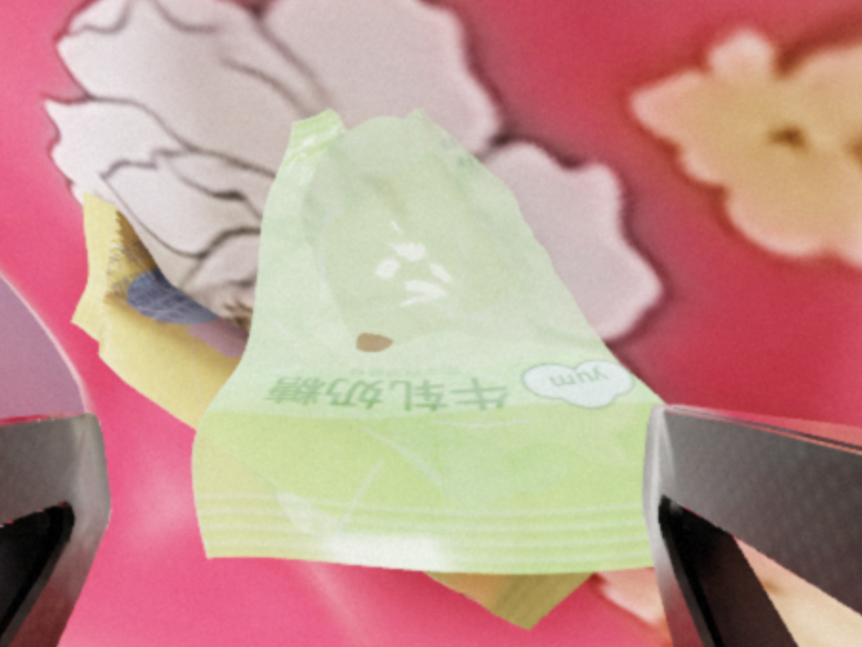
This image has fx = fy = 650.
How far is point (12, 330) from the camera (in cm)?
16.3
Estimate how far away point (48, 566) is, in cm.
6.4
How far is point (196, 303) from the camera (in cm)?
12.3
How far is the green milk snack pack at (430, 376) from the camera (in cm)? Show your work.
Actual span ≈ 6.5 cm
Edge pixels: (419, 570), (445, 129)
Apparent span = sqrt((445 - 419)^2 + (570 - 129)^2) = 442 px
Depth = focal length * actual span / apparent span = 650 * 6.5 / 442 = 9.6 cm
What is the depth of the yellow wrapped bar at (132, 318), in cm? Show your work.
Actual span ≈ 1.8 cm
Edge pixels: (99, 354), (169, 280)
Apparent span = sqrt((169 - 99)^2 + (354 - 280)^2) = 102 px
Depth = focal length * actual span / apparent span = 650 * 1.8 / 102 = 11.5 cm
